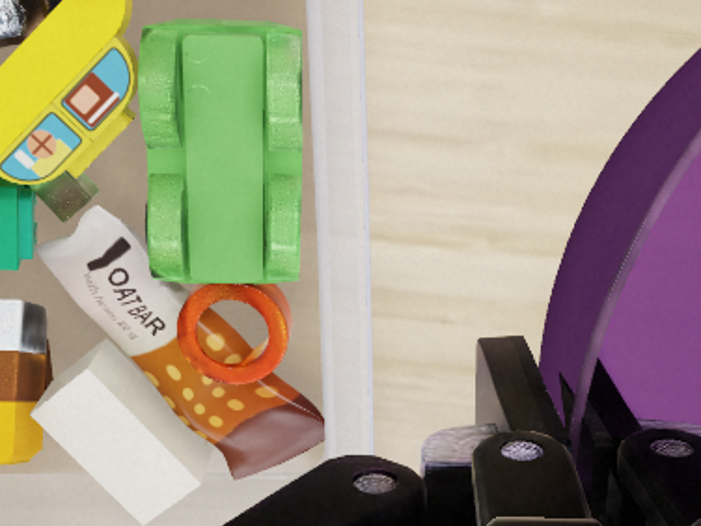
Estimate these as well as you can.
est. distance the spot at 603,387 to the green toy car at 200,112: 25 centimeters
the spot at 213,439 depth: 43 centimeters
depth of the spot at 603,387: 15 centimeters
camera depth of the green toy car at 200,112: 37 centimeters
